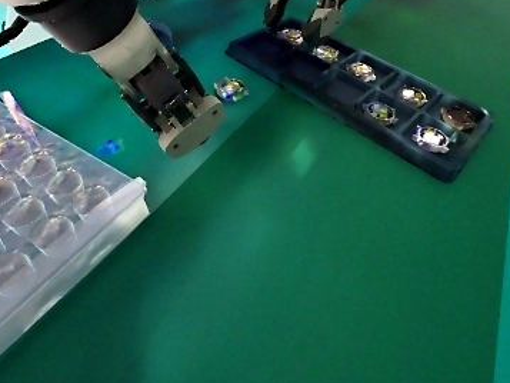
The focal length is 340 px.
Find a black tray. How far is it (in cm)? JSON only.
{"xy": [327, 89], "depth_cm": 47.4}
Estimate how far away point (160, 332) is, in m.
0.252
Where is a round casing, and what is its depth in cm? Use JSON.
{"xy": [457, 115], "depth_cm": 44.6}
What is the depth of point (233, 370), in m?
0.240
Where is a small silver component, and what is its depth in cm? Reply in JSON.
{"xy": [359, 72], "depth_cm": 49.4}
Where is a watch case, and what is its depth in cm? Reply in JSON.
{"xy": [436, 137], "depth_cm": 41.0}
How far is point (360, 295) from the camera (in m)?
0.286
